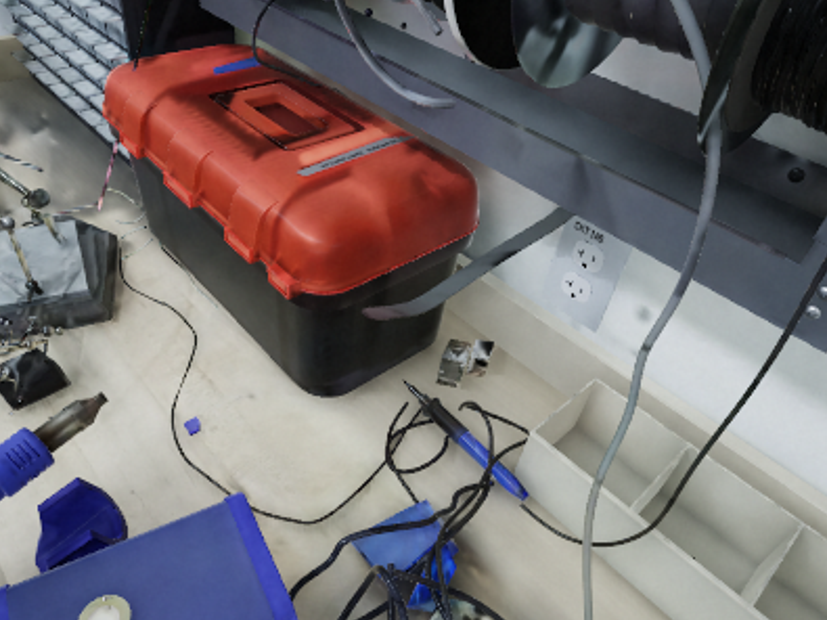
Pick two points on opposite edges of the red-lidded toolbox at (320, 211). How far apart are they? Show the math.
Physical span ≈ 46.1 cm
Endpoints: (169, 53), (437, 334)
Span in the image = √((437 − 169)² + (334 − 53)²) = 388 px
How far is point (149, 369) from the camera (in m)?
0.663
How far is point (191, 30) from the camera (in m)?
0.846
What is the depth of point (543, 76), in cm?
38.4
